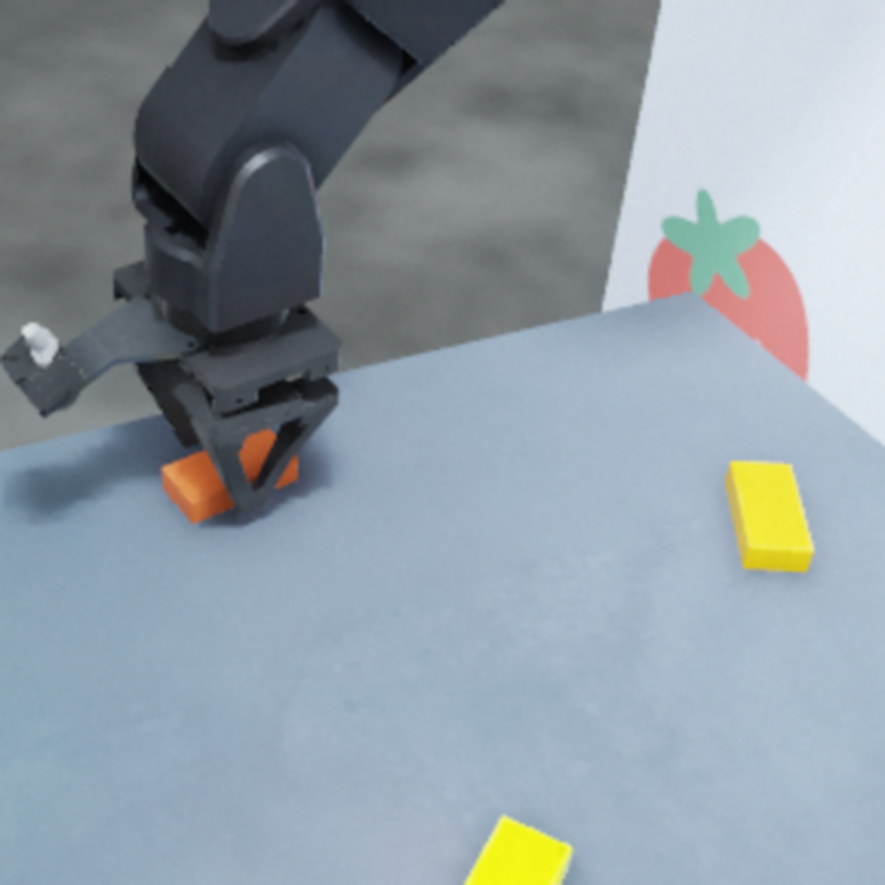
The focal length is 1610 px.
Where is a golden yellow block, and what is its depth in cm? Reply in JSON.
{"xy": [763, 514], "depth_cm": 76.6}
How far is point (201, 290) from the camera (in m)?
0.669
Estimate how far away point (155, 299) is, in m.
0.722
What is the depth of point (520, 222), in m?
2.294
